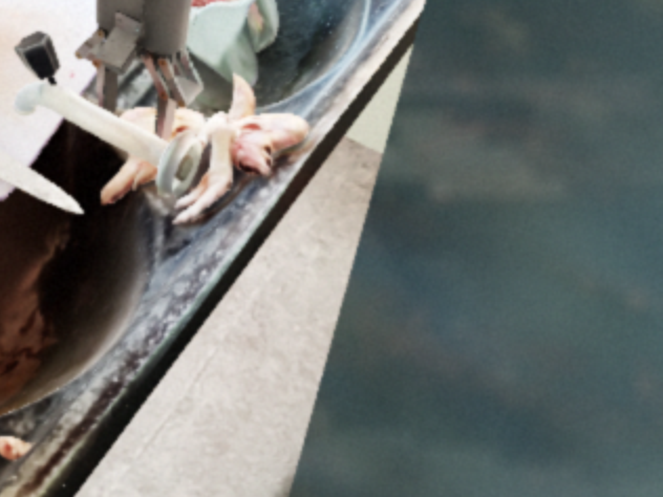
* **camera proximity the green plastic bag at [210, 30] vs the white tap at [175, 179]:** The white tap
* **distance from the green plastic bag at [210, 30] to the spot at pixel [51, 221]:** 0.28 m
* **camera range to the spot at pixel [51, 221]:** 1.76 m
